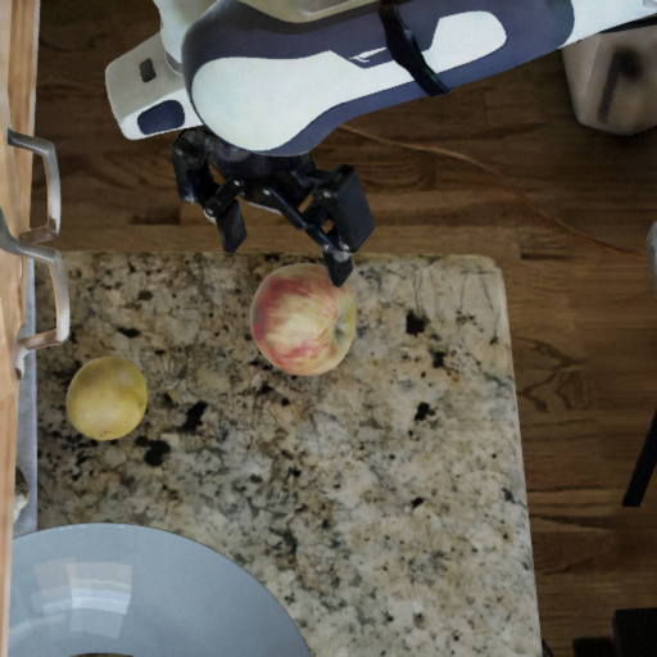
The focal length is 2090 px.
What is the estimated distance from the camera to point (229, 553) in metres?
1.492

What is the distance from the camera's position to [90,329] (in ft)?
5.211

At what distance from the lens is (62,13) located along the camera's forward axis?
9.694 feet

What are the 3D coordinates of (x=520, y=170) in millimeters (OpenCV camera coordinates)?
(262, -217, 2852)

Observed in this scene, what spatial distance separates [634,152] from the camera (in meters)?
2.882

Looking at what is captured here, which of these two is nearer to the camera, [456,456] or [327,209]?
[327,209]

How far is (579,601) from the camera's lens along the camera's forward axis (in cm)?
250.2

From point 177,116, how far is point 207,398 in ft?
0.914

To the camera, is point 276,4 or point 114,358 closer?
point 276,4

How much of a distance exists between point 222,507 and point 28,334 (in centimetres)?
19.5

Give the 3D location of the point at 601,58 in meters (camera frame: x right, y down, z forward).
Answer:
(0.363, -0.360, 2.782)

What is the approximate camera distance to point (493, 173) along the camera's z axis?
2.836 metres

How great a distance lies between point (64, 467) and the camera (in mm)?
1522

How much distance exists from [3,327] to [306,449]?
678 mm

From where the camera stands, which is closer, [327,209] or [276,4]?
[276,4]

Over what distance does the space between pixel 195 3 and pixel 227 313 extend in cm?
36.2

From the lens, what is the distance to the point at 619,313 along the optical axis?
2.733 m

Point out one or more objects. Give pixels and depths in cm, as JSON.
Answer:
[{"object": "round yellow fruit", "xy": [110, 398], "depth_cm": 149.5}]
